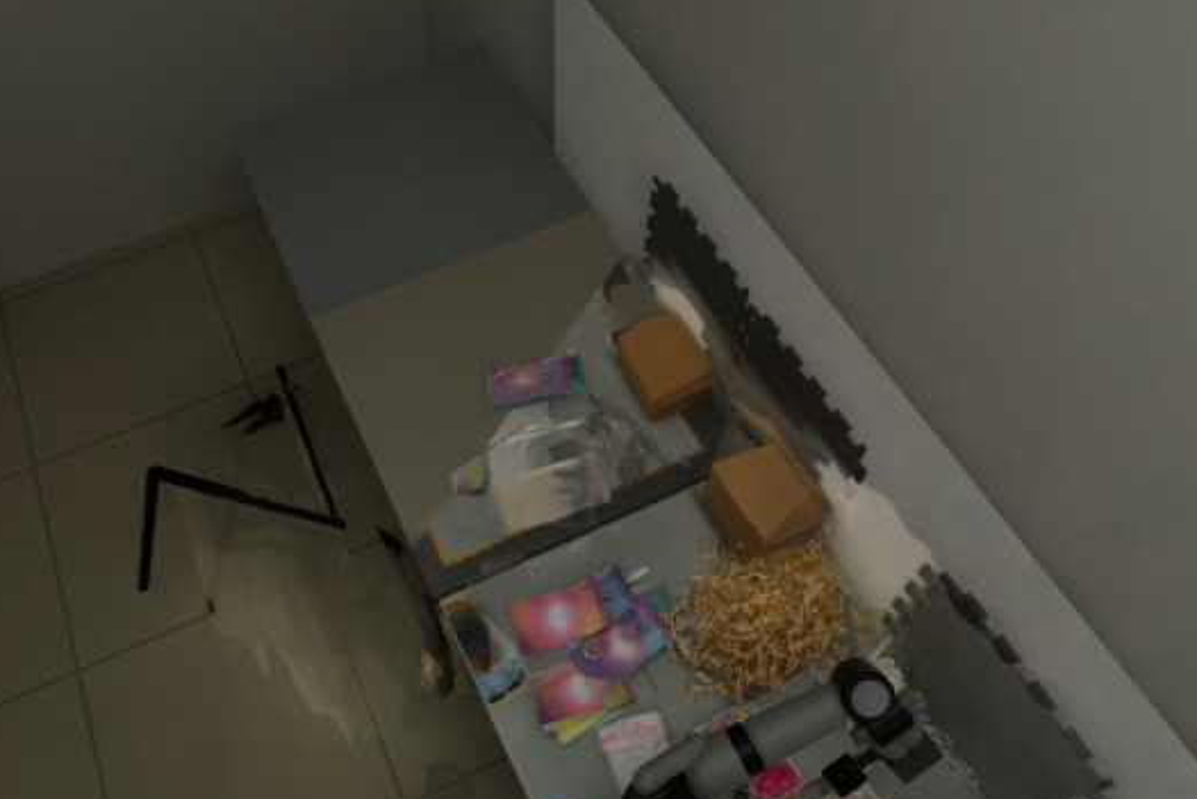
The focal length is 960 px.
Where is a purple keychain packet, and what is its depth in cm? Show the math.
Pixel: (636, 640)
Edge pixels: (585, 674), (659, 614)
Apparent size = √((659 - 585)² + (674 - 614)²) = 95 px
True size ≈ 14.9 cm
Distance = focal length · true size / apparent size = 960 · 14.9 / 95 = 150.6 cm
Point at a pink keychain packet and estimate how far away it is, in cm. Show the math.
Pixel: (529, 615)
Edge pixels: (514, 630), (602, 601)
Apparent size = √((602 - 514)² + (630 - 601)²) = 93 px
True size ≈ 14.7 cm
Distance = focal length · true size / apparent size = 960 · 14.7 / 93 = 151.7 cm
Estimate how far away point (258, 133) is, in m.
2.13
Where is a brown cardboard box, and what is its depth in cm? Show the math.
Pixel: (745, 486)
Edge pixels: (736, 455), (791, 543)
Apparent size = √((791 - 736)² + (543 - 455)²) = 104 px
True size ≈ 15.8 cm
Distance = focal length · true size / apparent size = 960 · 15.8 / 104 = 145.8 cm
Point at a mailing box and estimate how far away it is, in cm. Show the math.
Pixel: (661, 392)
Edge pixels: (636, 323), (686, 404)
Apparent size = √((686 - 636)² + (404 - 323)²) = 95 px
True size ≈ 17.3 cm
Distance = focal length · true size / apparent size = 960 · 17.3 / 95 = 174.8 cm
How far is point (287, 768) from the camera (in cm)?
212.5
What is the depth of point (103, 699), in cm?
222.5
